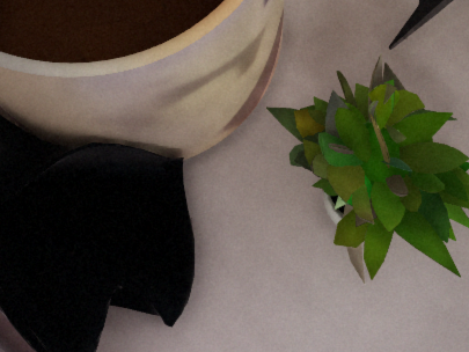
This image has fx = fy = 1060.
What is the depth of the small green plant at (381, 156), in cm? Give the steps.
True size ≈ 11.1 cm
Edges: (337, 70), (435, 261)
Size in the image = √((435 - 337)² + (261 - 70)²) = 215 px
Depth = focal length × true size / size in the image = 1060 × 11.1 / 215 = 54.7 cm
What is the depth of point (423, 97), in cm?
64.3
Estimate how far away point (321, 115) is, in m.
0.559
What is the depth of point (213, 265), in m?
0.615
